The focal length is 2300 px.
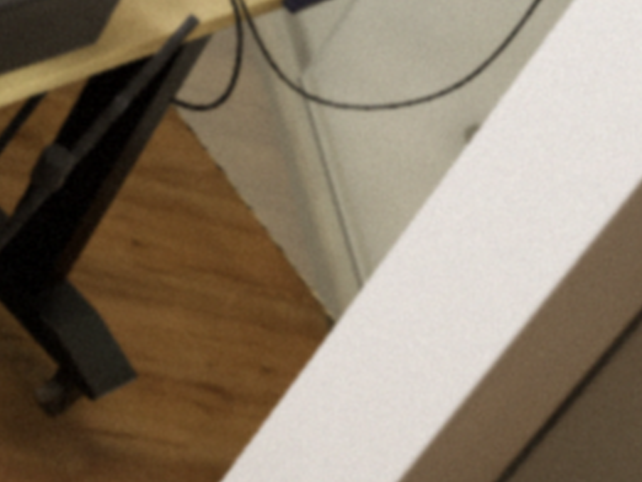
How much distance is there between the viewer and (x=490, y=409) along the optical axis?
127.0 centimetres

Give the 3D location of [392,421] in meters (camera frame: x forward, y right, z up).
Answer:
(1.318, 0.041, -0.103)

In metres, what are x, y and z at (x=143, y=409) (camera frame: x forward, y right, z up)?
(2.800, -0.216, -0.206)

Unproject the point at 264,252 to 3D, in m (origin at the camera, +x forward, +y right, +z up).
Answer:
(3.136, -0.077, -0.015)

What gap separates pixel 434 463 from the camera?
4.251 feet

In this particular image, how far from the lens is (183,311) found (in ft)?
9.730

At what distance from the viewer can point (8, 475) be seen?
102.82 inches

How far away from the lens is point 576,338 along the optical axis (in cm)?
124.1

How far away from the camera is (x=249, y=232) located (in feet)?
10.338

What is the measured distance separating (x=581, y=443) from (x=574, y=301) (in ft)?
0.383

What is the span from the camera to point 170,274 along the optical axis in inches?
118.33

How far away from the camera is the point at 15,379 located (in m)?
2.726

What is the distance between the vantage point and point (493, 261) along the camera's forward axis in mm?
1260
